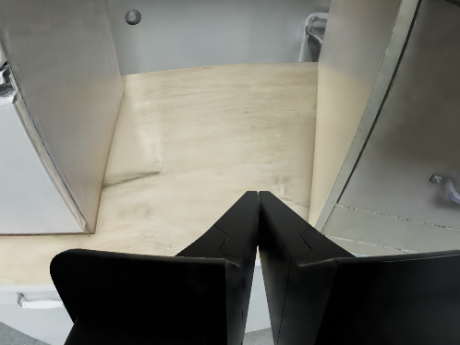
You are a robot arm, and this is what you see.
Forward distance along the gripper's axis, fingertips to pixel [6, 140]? 17.5 cm
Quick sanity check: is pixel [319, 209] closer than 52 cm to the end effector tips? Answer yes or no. Yes
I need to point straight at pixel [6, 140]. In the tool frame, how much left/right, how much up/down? Left 28.8 cm, down 2.5 cm
